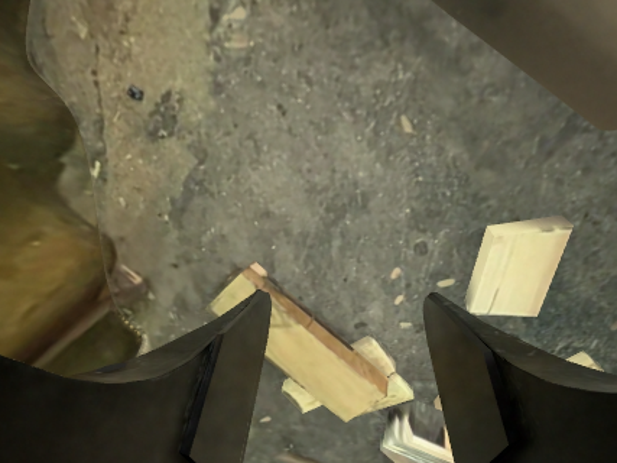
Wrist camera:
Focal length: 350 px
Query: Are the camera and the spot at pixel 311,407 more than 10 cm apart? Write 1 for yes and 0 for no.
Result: 1
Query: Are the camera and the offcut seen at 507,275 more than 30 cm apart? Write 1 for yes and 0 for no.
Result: 0
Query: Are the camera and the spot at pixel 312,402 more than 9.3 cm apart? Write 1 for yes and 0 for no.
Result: 1
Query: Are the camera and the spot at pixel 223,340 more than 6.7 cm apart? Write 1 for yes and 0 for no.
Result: 1
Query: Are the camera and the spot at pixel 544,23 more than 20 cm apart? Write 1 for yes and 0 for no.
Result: 0
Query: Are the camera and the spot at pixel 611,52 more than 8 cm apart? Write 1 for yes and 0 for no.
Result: 1
